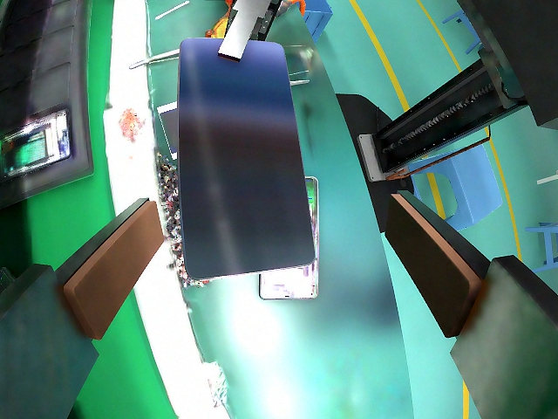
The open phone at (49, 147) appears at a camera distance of 29.7 cm.
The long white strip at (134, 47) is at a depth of 35.7 cm.
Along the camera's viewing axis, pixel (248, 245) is 15.9 cm out.
